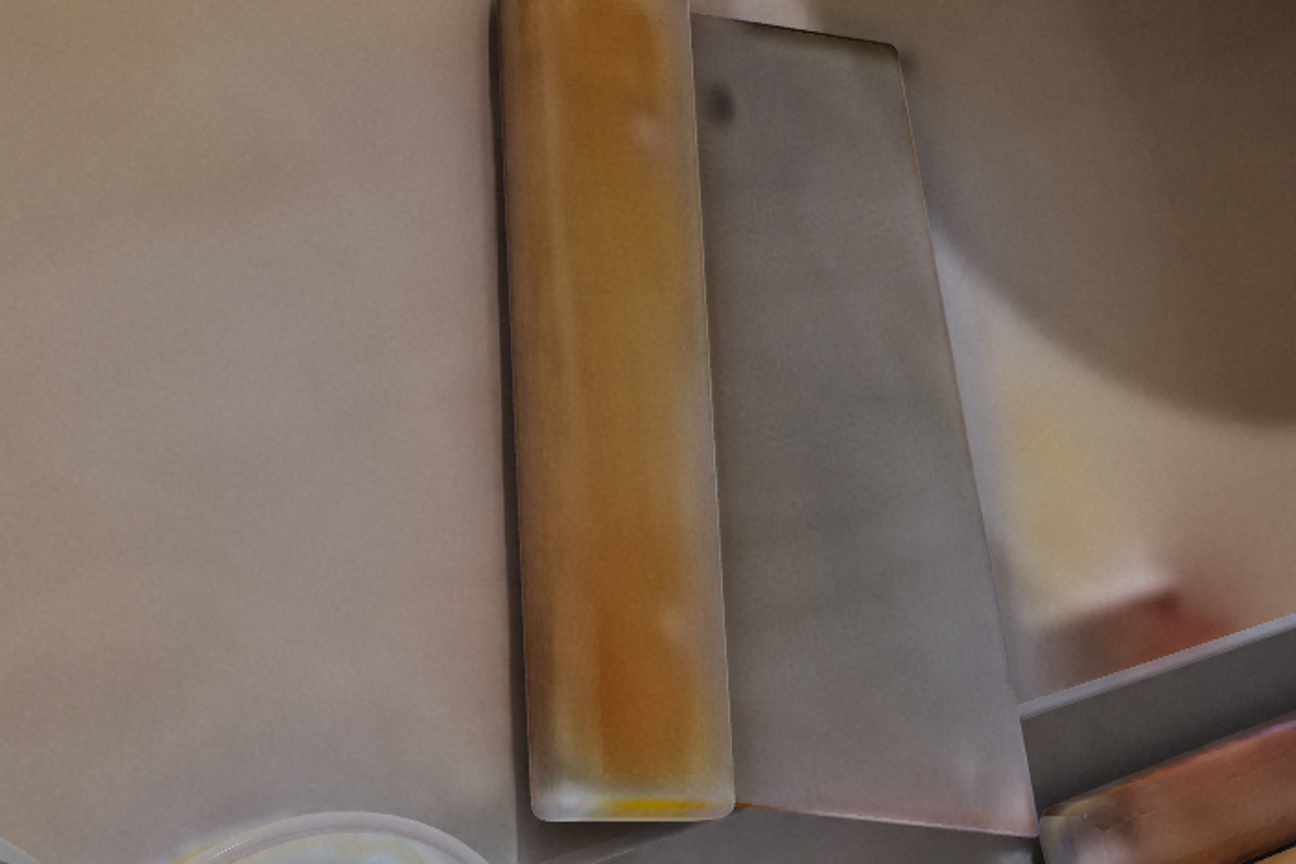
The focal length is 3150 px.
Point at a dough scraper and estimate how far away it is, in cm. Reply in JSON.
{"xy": [705, 328], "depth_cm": 55.7}
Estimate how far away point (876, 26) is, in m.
0.61
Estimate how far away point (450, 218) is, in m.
0.55
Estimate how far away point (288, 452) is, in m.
0.53
